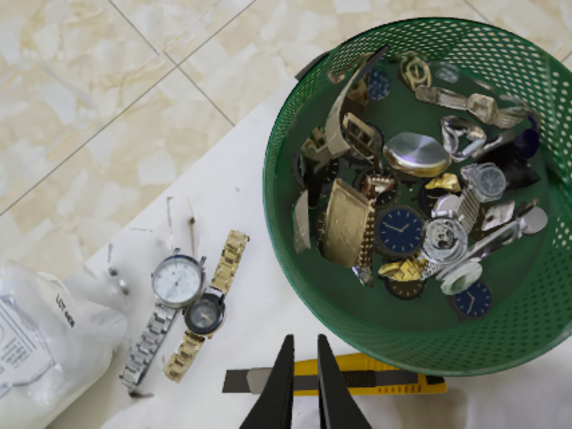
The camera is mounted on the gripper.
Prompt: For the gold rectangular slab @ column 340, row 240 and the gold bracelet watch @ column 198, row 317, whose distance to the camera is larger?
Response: gold bracelet watch

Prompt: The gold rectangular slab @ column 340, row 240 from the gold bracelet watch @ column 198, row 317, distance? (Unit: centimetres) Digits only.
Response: 12.4

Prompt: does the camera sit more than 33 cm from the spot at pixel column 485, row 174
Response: no

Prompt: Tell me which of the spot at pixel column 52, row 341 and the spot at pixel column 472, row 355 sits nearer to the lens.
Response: spot at pixel column 472, row 355

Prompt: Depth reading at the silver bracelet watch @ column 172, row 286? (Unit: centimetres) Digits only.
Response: 20.3

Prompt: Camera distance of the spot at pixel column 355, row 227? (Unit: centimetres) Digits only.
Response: 17.2

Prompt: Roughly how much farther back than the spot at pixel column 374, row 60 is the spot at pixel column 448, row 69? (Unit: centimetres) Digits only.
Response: 7.9

